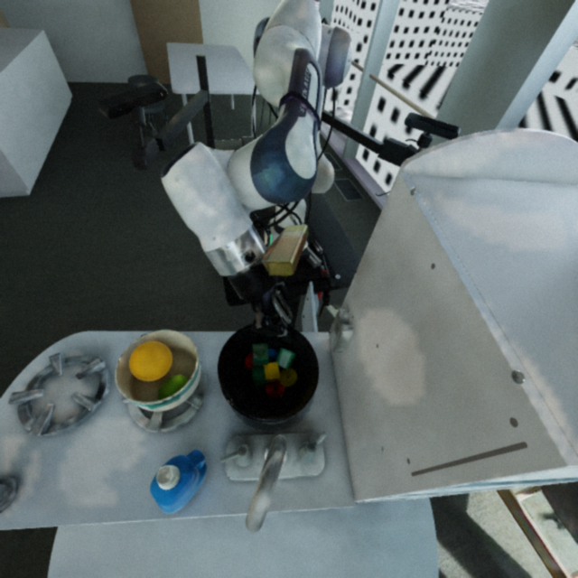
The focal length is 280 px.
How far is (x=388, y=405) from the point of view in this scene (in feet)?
1.072

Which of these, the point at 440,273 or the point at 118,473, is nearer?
the point at 440,273

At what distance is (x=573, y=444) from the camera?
14.6 cm

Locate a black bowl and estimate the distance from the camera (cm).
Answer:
(251, 399), 49.1 cm

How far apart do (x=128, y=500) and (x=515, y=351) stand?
0.512 metres

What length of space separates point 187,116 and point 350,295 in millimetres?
871

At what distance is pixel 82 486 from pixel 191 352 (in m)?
0.235

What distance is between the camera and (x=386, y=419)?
1.092 feet

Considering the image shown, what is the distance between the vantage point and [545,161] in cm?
31.3

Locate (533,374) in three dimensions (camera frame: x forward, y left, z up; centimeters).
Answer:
(17.0, -14.8, -5.2)

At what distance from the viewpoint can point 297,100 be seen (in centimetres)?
38.6

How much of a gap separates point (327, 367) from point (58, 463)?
461 mm

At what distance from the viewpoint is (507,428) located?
0.567 feet

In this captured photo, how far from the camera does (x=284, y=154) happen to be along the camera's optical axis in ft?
1.156

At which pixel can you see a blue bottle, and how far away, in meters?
[172,502], 0.343 meters

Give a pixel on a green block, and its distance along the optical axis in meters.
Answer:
[260, 356], 0.499 meters

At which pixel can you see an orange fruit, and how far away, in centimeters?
(150, 365), 44.4 centimeters

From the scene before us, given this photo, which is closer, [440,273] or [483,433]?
[483,433]

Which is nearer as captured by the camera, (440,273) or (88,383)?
(440,273)

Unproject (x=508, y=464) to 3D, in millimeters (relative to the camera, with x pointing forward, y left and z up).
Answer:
(172, -134, -108)

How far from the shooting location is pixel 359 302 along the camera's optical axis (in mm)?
428
